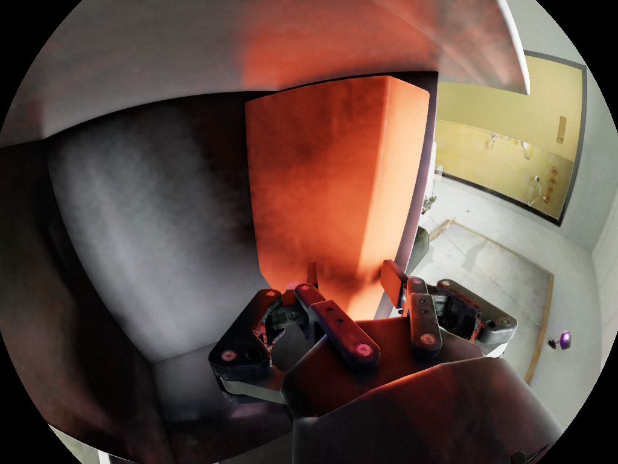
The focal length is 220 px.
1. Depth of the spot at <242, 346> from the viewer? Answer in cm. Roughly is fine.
7 cm
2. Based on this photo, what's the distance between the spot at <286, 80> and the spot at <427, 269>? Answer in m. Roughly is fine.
1.56 m
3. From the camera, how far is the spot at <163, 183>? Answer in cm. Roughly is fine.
23 cm
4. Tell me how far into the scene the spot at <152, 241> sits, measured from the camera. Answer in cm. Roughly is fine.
25 cm
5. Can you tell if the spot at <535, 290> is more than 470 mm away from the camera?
yes
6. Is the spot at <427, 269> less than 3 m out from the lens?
yes
